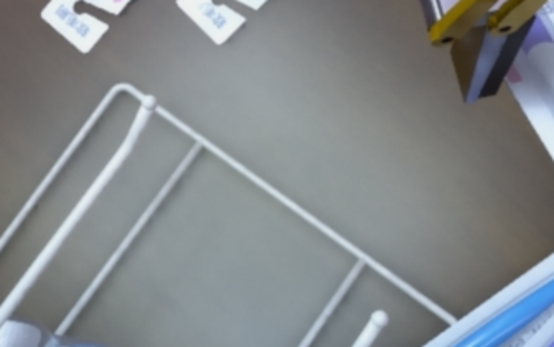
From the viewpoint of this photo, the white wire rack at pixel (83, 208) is 39.8 cm away.
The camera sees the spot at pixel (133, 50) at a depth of 71.2 cm.
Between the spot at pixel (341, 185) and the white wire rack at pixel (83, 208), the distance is 29.6 cm.
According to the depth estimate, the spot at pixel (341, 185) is 67.6 cm from the camera.
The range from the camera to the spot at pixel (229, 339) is 67.1 cm.
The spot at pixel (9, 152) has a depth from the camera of 71.5 cm.
